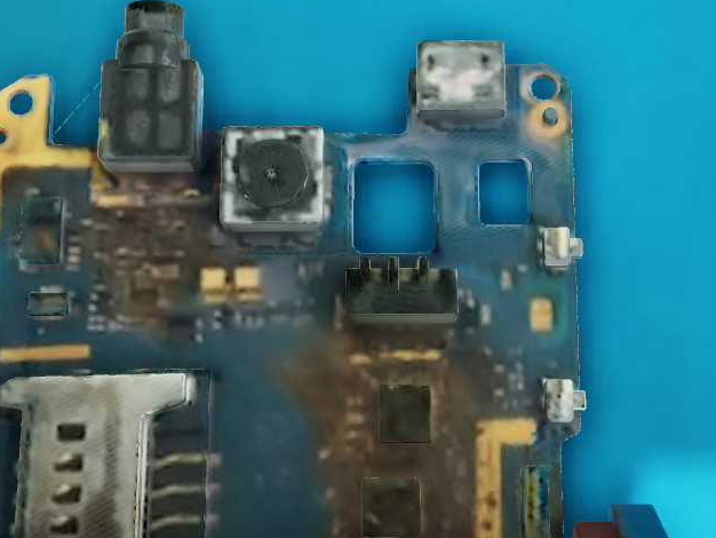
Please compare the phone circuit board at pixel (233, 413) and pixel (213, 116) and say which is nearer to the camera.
phone circuit board at pixel (233, 413)
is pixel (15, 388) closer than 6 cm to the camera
no
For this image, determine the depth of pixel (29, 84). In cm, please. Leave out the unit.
12.5
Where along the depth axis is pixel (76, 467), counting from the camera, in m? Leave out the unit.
0.116
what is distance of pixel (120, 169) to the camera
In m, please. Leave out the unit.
0.122
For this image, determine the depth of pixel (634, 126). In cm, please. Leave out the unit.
14.1
